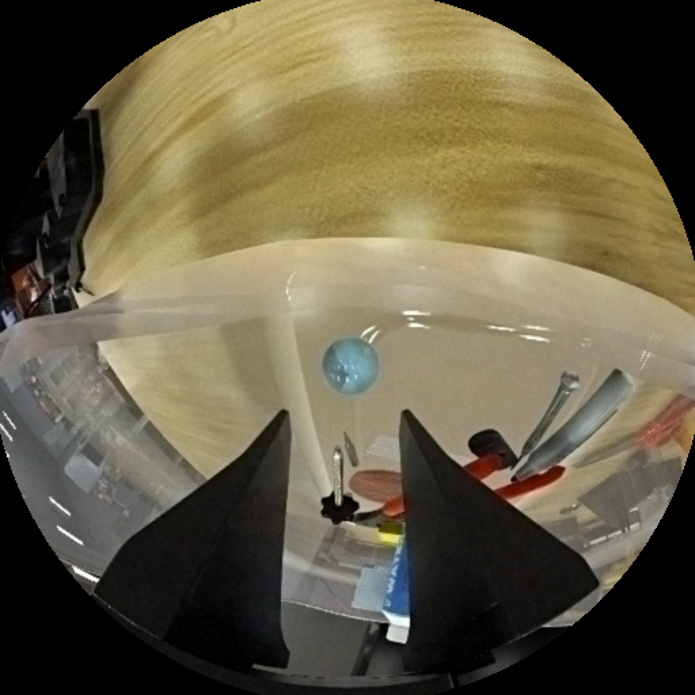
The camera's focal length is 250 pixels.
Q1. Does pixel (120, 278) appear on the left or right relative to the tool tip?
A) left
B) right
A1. A)

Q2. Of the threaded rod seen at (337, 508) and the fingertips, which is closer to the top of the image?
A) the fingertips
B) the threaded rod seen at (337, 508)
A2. A)

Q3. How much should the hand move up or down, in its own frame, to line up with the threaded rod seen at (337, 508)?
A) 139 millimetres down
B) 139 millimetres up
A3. A)

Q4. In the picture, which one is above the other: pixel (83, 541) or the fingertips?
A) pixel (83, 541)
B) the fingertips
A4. B)

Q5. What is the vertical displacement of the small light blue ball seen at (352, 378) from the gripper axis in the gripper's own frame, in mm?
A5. 16 millimetres up

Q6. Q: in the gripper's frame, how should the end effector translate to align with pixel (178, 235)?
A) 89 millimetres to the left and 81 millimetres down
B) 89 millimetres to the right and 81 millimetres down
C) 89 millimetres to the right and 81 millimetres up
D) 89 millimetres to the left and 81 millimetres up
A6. D)

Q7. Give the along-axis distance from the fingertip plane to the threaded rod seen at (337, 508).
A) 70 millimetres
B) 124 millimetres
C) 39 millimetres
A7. A)

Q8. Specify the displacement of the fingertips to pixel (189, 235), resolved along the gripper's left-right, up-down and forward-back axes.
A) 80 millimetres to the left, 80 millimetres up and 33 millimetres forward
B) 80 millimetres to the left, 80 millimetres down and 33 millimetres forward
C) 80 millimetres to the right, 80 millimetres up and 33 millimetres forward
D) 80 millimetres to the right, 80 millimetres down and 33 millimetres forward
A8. A)

